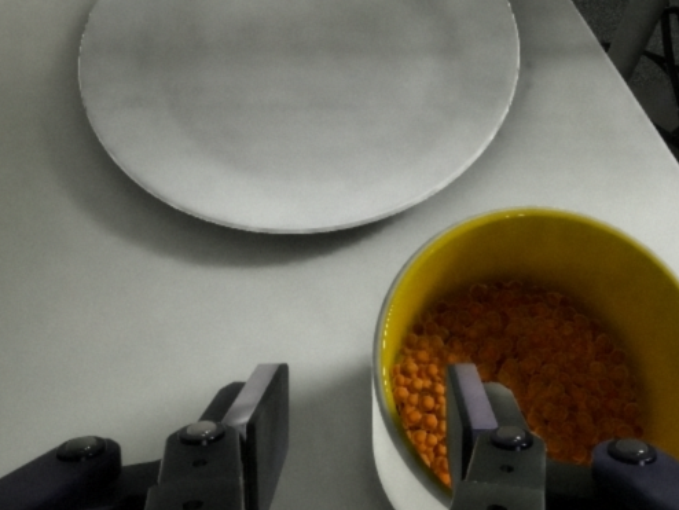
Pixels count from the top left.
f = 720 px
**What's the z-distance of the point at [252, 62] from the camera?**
Around 0.323 m.

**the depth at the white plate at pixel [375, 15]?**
Around 0.332 m.

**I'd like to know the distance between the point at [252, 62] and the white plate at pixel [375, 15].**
Around 0.063 m.

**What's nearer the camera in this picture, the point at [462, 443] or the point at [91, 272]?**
The point at [462, 443].

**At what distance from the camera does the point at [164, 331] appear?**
Around 0.276 m.

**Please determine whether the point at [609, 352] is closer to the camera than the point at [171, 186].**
Yes.

